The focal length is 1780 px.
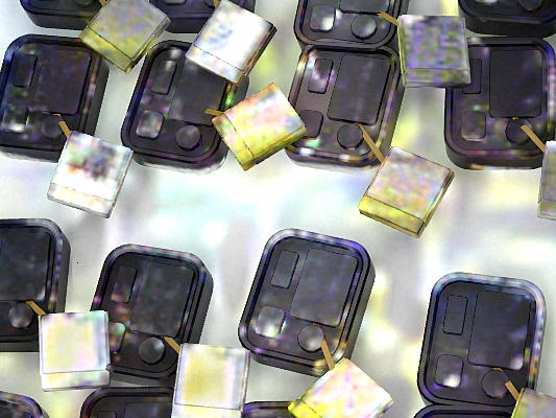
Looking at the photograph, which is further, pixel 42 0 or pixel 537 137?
pixel 42 0

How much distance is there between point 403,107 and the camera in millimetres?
666

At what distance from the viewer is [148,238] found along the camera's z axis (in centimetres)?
66.7

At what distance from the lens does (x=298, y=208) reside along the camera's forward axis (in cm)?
65.8

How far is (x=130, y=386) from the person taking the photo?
0.65 m

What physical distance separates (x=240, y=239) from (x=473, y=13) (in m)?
0.12

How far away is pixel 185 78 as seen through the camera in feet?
2.22

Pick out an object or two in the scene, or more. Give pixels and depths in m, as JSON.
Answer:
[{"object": "black electronic module", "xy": [492, 135], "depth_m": 0.644}]

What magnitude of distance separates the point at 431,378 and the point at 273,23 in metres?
0.16

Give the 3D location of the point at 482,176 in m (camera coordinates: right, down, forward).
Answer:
(0.074, -0.012, 0.649)

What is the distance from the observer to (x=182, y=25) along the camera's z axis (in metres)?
0.69

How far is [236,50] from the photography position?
26.45 inches

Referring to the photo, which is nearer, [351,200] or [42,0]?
[351,200]

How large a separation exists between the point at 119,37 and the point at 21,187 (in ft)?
0.23

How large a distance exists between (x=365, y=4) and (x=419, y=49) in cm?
3.5

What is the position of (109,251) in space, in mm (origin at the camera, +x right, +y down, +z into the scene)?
(-63, 16, 668)

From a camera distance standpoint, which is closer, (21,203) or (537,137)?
(537,137)

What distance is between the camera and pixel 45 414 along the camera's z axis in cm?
63.8
